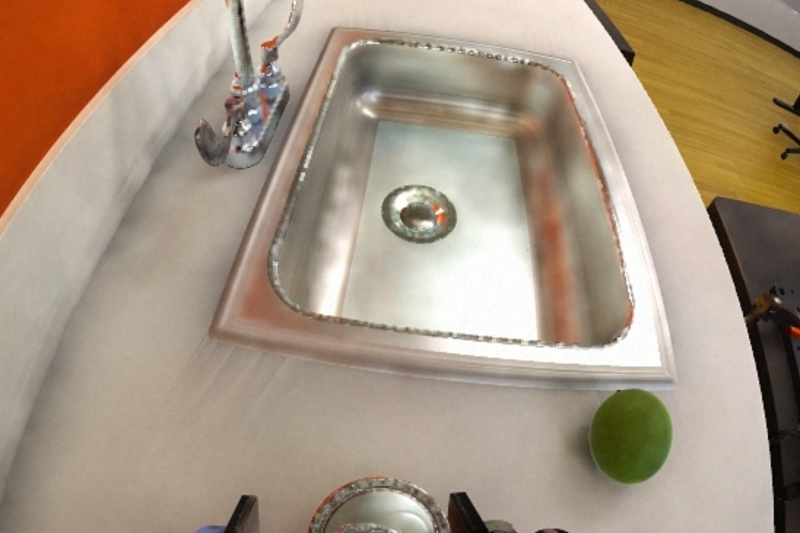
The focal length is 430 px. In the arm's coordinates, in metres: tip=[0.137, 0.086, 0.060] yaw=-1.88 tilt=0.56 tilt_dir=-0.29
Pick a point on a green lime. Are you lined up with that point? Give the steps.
Green lime: pixel (625, 418)
Going straight down, the gripper lands at: (352, 505)
Gap right in the picture: about 0.161 m
Gap up in the picture: about 0.027 m
Picture right, in the arm's axes = (cos(yaw), sin(yaw)) = (cos(-1.88), sin(-1.88)) = (-0.304, -0.953)
Picture up, in the arm's axes = (-sin(yaw), cos(yaw)) = (0.953, -0.304)
Move = gap right * picture right + gap up * picture up = 0.161 * (-0.304, -0.953) + 0.027 * (0.953, -0.304) = (-0.023, -0.162) m
Target = tip + move = (0.137, 0.086) + (-0.023, -0.162) = (0.114, -0.076) m
Distance to move = sqrt((-0.023)^2 + (-0.162)^2) = 0.164 m
Lined up (within 0.02 m)? 0.164 >= 0.02, so no
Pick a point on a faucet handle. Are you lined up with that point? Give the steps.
Faucet handle: pixel (215, 156)
Going straight down, the gripper lands at: (352, 505)
Gap right in the picture: about -0.093 m
Gap up in the picture: about 0.214 m
Picture right, in the arm's axes = (cos(yaw), sin(yaw)) = (cos(-1.88), sin(-1.88)) = (-0.304, -0.953)
Picture up, in the arm's axes = (-sin(yaw), cos(yaw)) = (0.953, -0.304)
Move = gap right * picture right + gap up * picture up = -0.093 * (-0.304, -0.953) + 0.214 * (0.953, -0.304) = (0.232, 0.024) m
Target = tip + move = (0.137, 0.086) + (0.232, 0.024) = (0.369, 0.110) m
Distance to move = sqrt(0.232^2 + 0.024^2) = 0.233 m
Lined up (within 0.02 m)? 0.233 >= 0.02, so no
